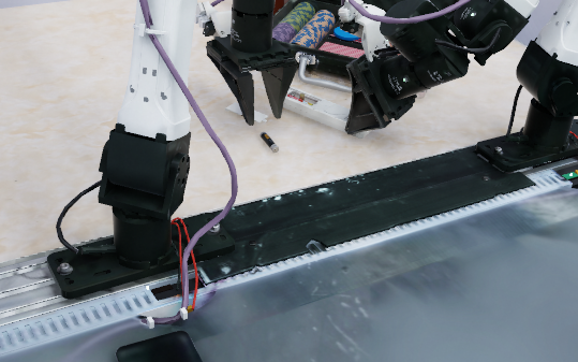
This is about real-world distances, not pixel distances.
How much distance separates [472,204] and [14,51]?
77.3 centimetres

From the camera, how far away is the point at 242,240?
3.154 feet

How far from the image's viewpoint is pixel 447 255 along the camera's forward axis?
0.969 metres

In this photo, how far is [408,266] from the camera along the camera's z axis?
3.102 feet

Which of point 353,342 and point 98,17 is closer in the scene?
point 353,342

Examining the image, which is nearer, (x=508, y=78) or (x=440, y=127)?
(x=440, y=127)

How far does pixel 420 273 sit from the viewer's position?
938 mm

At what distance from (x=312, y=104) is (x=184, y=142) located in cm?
38.1

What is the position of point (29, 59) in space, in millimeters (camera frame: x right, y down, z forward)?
(-415, -194, 1312)

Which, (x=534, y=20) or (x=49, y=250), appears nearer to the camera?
(x=49, y=250)

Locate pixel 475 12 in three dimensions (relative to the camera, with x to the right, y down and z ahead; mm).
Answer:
(234, -211, 1028)

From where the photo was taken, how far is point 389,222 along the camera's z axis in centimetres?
101.1

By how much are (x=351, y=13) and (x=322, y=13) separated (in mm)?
379

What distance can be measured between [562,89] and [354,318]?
44.5 centimetres

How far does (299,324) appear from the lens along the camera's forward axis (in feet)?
2.801

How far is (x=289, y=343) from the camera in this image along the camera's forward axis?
0.831 metres

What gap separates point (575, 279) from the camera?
94.9cm
